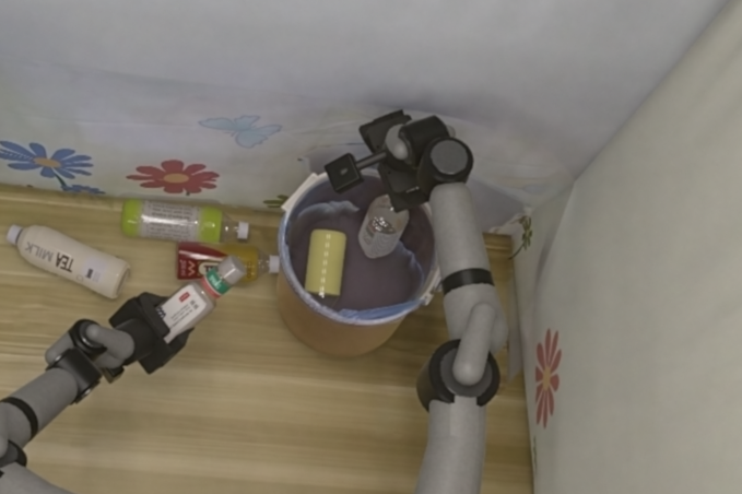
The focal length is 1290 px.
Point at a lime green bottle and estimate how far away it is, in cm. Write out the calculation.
Pixel: (173, 215)
Opposite edges: (121, 216), (239, 227)
Size in the image = √((239 − 121)² + (227 − 216)²) = 119 px
Physical size ≈ 19.8 cm
Depth = focal length × physical size / size in the image = 1290 × 19.8 / 119 = 214.6 cm
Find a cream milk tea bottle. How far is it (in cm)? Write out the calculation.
Pixel: (59, 257)
Opposite edges: (17, 235), (125, 282)
Size in the image = √((125 − 17)² + (282 − 235)²) = 118 px
Physical size ≈ 19.3 cm
Depth = focal length × physical size / size in the image = 1290 × 19.3 / 118 = 211.0 cm
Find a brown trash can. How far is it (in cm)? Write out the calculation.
Pixel: (346, 339)
Opposite edges: (276, 298), (383, 342)
Size in the image = √((383 − 276)² + (342 − 298)²) = 116 px
Physical size ≈ 19.2 cm
Depth = focal length × physical size / size in the image = 1290 × 19.2 / 116 = 213.5 cm
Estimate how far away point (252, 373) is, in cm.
218.7
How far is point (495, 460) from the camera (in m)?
2.19
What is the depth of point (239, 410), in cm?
217.2
